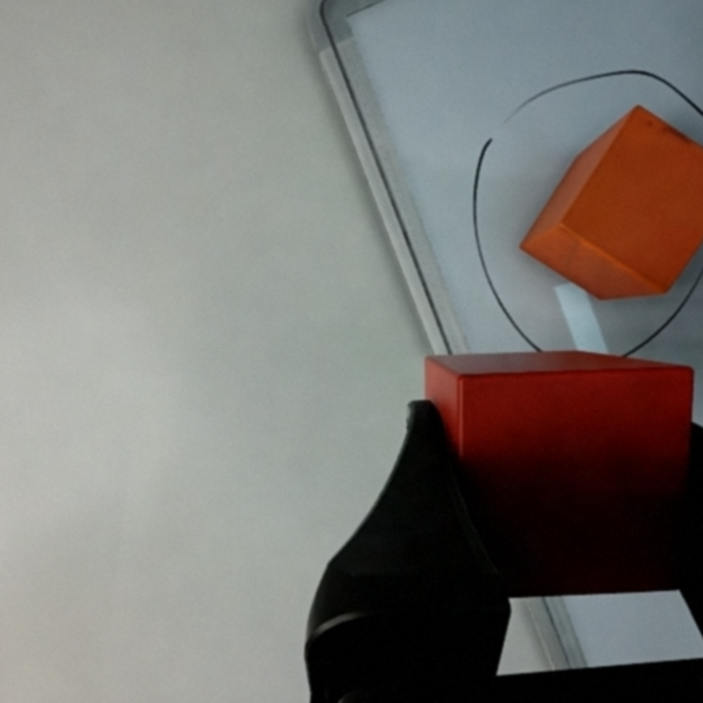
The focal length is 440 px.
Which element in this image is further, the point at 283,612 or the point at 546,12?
the point at 283,612

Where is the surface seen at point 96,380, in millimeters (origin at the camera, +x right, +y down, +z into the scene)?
(-136, 16, 240)

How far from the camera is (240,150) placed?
0.229 m

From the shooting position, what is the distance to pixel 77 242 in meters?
0.235

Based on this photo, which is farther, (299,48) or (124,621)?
(124,621)

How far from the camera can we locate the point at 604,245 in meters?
0.161

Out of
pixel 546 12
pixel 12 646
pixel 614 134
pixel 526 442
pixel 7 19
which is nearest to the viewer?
pixel 526 442

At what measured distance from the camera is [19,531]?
0.815 feet

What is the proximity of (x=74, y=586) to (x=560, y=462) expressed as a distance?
281mm

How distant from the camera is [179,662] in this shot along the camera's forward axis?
9.88 inches

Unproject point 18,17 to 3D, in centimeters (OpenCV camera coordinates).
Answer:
(-16.0, -16.1, 22.9)

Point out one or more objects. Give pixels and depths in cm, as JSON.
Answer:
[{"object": "orange cube", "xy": [662, 214], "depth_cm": 15.9}]

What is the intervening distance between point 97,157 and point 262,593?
24.9 centimetres

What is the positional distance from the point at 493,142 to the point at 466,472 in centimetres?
17.8

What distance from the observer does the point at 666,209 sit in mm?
159

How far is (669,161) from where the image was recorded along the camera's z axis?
158 millimetres

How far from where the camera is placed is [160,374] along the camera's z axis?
23.9cm

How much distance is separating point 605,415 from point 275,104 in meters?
0.214
